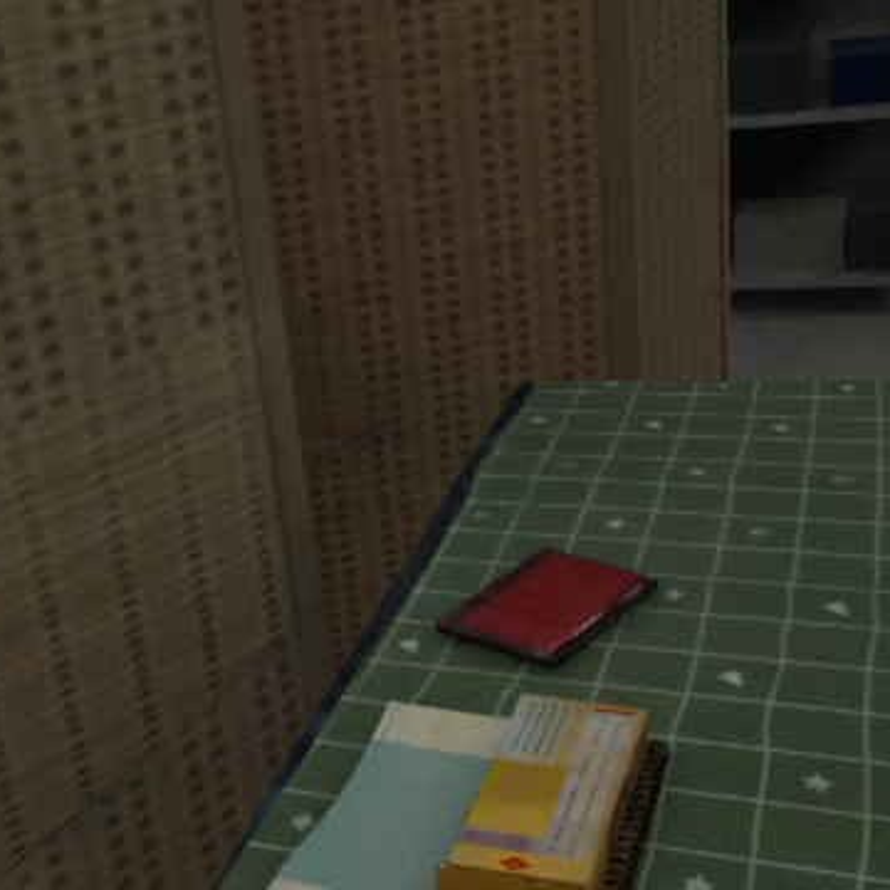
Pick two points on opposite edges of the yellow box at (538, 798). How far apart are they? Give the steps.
Actual size ≈ 6.9 cm
Edge pixels: (484, 780), (622, 826)
Size in the image = sqrt((622 - 484)^2 + (826 - 780)^2) = 145 px
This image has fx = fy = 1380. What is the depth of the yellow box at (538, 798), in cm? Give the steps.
Distance = focal length * actual size / size in the image = 1380 * 6.9 / 145 = 65.7 cm
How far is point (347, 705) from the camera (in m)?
0.837
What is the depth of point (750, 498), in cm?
102.3
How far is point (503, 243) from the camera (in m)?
1.431
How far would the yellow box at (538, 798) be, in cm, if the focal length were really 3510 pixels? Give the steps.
Distance = focal length * actual size / size in the image = 3510 * 6.9 / 145 = 167.0 cm
